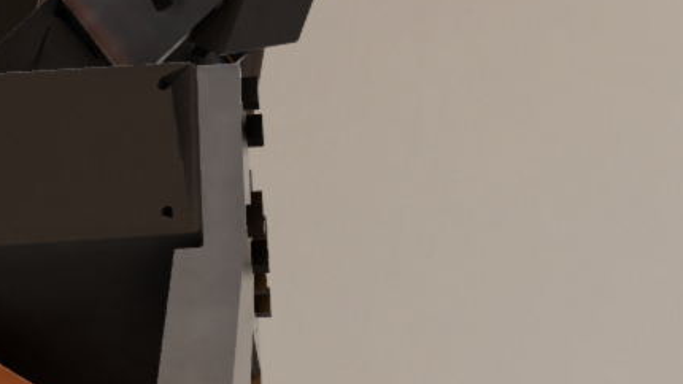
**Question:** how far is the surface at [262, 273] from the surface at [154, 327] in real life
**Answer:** 0.015 meters

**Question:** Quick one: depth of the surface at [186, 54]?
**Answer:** 0.806 meters

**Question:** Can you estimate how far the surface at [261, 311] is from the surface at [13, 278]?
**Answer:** 0.038 meters

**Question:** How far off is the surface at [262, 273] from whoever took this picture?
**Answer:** 0.584 meters

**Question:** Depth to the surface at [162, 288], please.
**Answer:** 0.572 meters

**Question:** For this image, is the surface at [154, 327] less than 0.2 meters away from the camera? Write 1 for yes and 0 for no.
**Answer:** 0

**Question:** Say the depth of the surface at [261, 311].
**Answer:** 0.592 meters

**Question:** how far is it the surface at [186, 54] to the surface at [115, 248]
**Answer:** 0.245 meters

